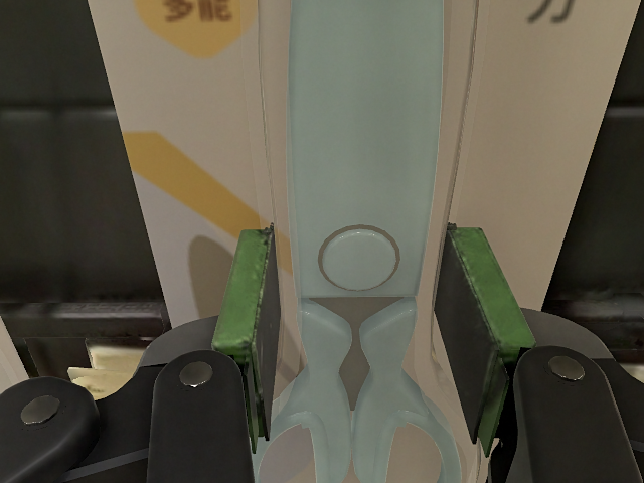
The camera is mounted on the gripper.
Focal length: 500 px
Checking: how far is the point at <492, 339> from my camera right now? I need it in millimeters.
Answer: The point at <492, 339> sits about 77 mm away.
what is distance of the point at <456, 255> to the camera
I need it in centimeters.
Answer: It's about 9.7 cm away.
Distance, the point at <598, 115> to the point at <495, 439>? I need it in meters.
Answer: Estimated: 0.107 m.
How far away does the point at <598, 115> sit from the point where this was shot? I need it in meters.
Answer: 0.097 m.
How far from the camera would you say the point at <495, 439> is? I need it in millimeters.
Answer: About 158 mm.
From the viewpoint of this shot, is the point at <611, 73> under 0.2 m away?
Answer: Yes
